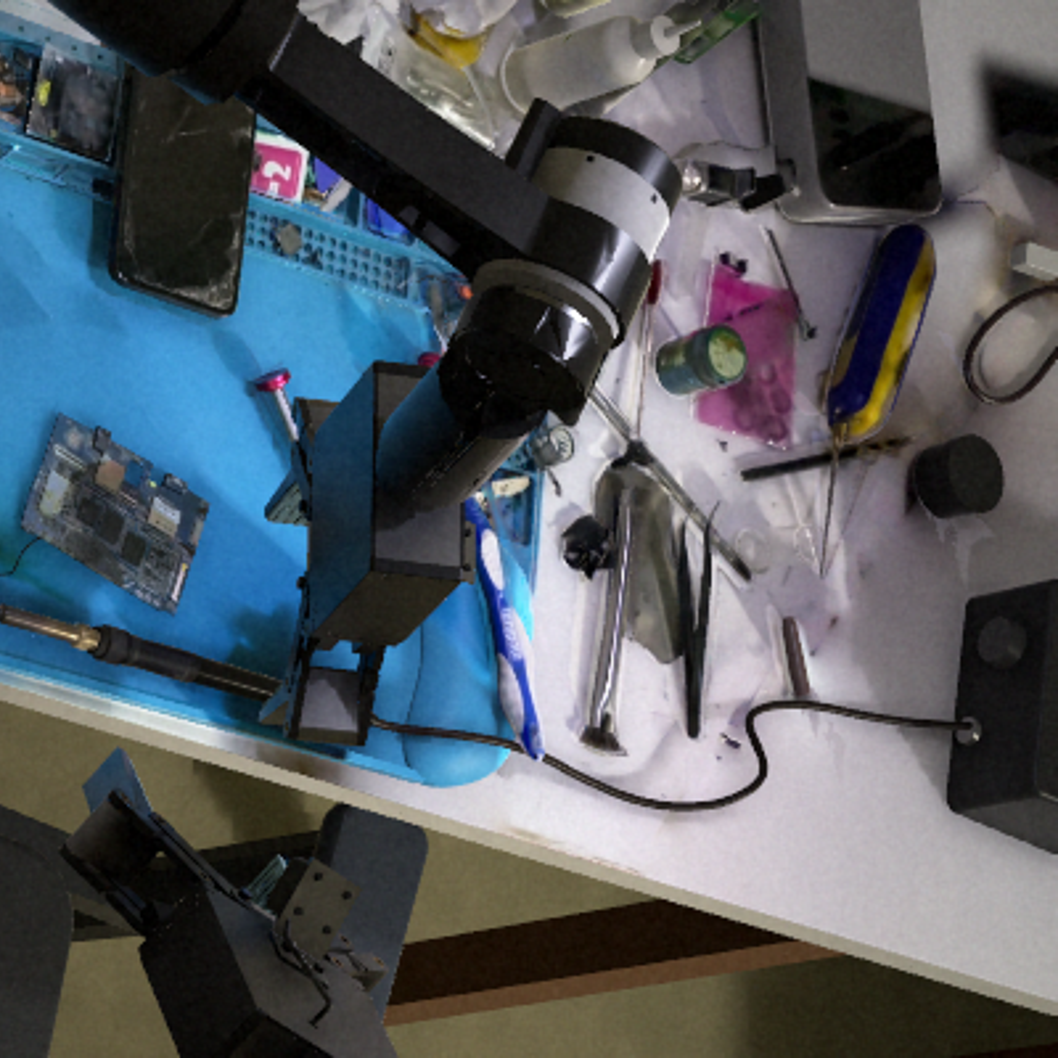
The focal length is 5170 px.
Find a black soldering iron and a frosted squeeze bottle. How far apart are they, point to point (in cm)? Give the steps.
Black soldering iron: pixel (178, 662), depth ≈ 235.9 cm
Frosted squeeze bottle: pixel (607, 51), depth ≈ 252.2 cm
Difference across the image ≈ 36.0 cm
Depth difference = 252.2 − 235.9 = 16.3 cm
Straight-line distance = √(difference across the image² + depth difference²) = √(36.0² + 16.3²) = 39.5 cm
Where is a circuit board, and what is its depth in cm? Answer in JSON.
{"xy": [93, 482], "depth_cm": 236.2}
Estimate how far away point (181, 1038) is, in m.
2.007
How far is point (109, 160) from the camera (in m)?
2.408
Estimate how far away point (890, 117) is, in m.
2.705
